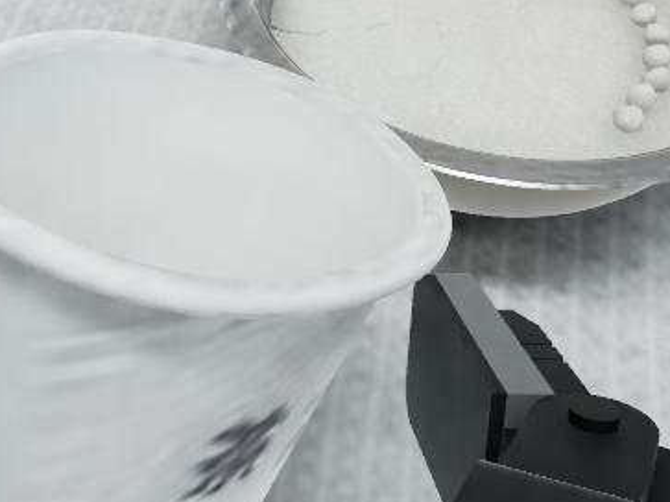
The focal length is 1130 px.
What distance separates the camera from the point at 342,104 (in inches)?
7.24

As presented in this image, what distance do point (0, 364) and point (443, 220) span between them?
0.063 metres

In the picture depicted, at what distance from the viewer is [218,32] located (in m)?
0.298

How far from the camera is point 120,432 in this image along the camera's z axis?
146 millimetres

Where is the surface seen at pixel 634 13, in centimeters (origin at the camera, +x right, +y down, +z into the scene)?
(7.2, -5.9, 28.7)

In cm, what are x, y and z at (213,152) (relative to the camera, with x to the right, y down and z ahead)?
(-2.1, -1.7, 19.5)

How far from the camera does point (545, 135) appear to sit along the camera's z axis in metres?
0.261

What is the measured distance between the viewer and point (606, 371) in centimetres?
24.5

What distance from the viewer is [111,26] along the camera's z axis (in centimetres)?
29.6

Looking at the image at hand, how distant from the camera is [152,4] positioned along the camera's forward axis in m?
0.303

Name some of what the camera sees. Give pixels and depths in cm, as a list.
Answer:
- white paper cup (93, 209): 19.6 cm

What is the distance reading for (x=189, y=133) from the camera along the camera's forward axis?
0.193 meters
